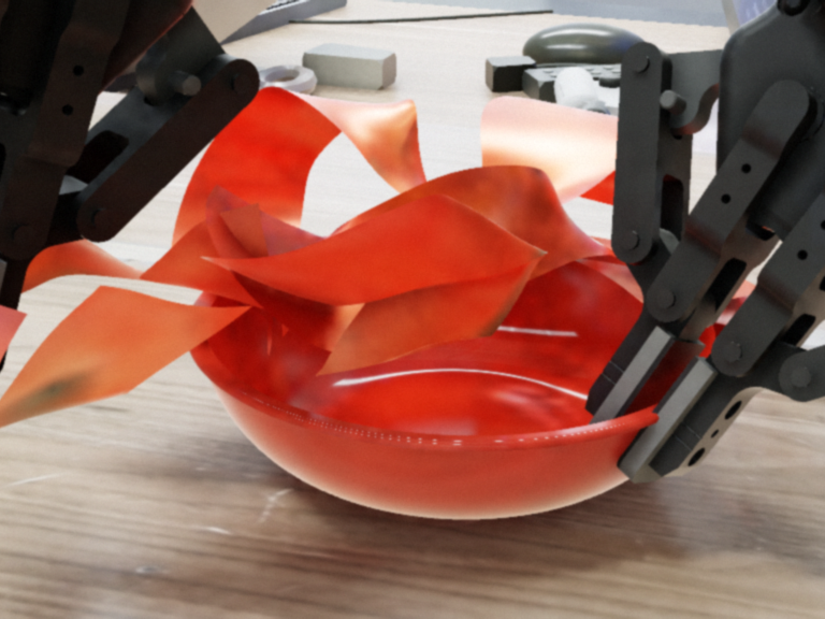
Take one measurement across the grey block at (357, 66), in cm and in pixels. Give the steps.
Actual size: about 7.8 cm
Endpoints: (302, 61), (396, 70)
Apparent size = sqrt((396 - 302)^2 + (70 - 61)^2) = 94 px
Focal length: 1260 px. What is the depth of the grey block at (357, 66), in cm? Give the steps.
Depth = focal length * actual size / apparent size = 1260 * 7.8 / 94 = 104.6 cm
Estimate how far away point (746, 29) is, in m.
0.325
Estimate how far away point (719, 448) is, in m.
0.407
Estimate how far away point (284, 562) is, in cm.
33.9
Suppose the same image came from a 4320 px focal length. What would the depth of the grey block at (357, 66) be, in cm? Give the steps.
Depth = focal length * actual size / apparent size = 4320 * 7.8 / 94 = 358.5 cm
